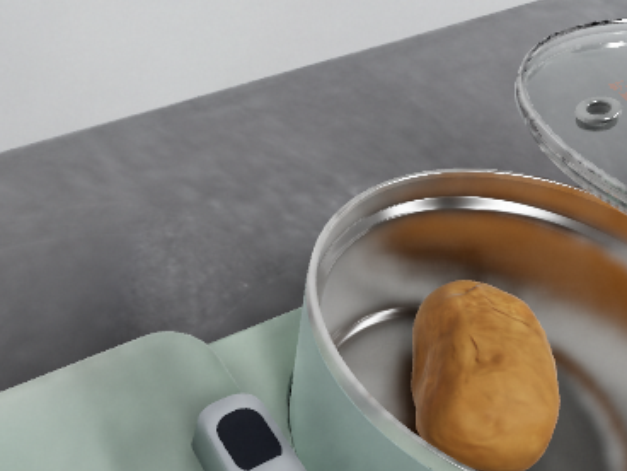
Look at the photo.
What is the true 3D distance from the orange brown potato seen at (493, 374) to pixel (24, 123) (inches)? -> 17.2 inches
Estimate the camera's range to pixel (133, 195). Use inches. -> 18.6 inches
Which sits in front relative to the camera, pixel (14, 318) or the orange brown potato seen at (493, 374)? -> the orange brown potato seen at (493, 374)
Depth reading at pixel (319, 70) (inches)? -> 25.8 inches
